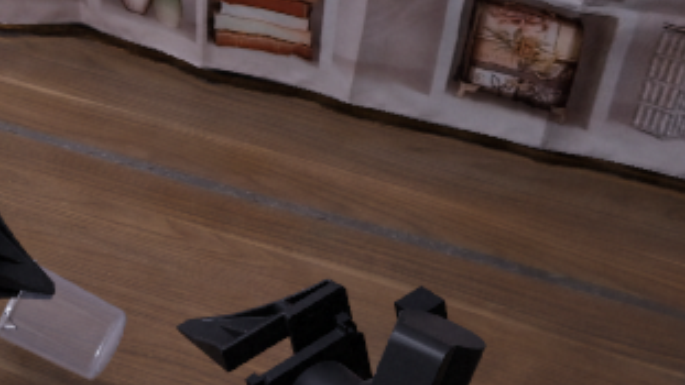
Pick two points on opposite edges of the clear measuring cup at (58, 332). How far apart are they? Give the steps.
Actual span ≈ 6.7 cm
Edge pixels: (46, 358), (81, 288)
Span in pixels = √((81 − 46)² + (358 − 288)²) = 78 px
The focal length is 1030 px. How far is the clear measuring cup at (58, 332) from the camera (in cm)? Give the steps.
Distance from the camera = focal length × actual span ÷ span in pixels = 1030 × 6.7 ÷ 78 = 88.5 cm
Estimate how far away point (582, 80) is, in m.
1.205
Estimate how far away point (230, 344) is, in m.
0.704
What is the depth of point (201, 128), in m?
1.337
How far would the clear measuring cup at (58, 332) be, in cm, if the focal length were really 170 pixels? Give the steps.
Distance from the camera = focal length × actual span ÷ span in pixels = 170 × 6.7 ÷ 78 = 14.6 cm
